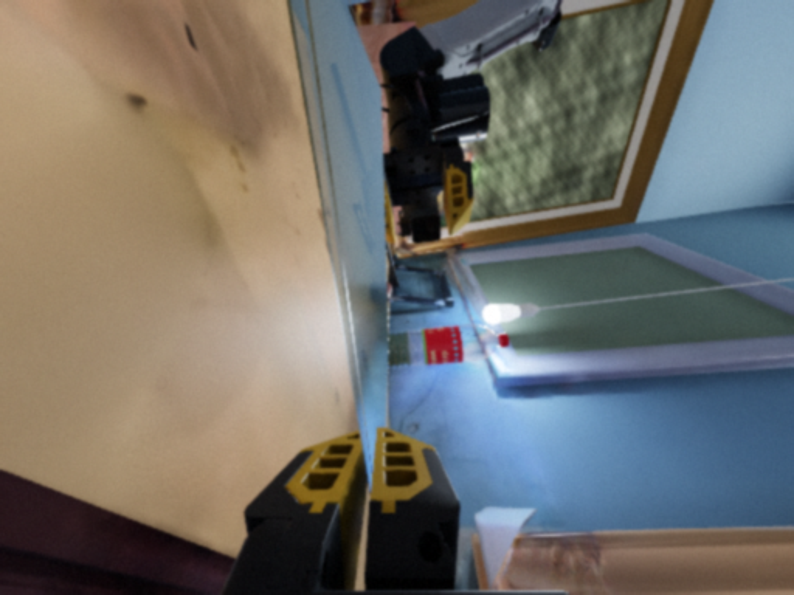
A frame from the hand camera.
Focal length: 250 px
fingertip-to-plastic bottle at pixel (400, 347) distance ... 15 inches
